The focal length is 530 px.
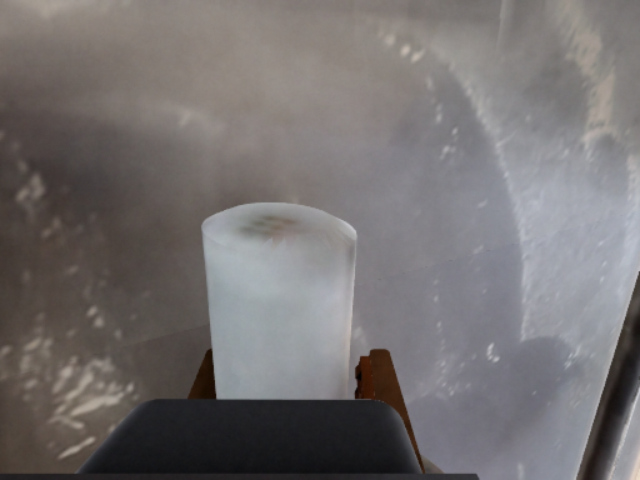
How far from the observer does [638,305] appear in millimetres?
363

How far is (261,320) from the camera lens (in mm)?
84

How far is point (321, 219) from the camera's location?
92 mm

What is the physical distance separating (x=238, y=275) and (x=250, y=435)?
46mm

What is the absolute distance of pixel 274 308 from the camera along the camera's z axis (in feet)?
0.273

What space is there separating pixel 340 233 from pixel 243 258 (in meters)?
0.017

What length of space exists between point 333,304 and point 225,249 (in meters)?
0.020

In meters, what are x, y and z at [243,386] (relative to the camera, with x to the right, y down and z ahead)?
(-0.013, 0.025, 0.090)

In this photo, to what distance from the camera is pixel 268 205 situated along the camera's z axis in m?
0.098

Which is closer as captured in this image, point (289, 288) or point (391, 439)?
point (391, 439)

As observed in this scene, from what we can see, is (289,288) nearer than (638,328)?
Yes

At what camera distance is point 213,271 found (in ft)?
0.287

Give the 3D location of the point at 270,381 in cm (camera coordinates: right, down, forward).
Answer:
(-0.8, 2.3, 8.8)

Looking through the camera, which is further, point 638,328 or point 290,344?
point 638,328

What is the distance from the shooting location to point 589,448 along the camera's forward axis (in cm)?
42.1

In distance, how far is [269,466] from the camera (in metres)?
0.034
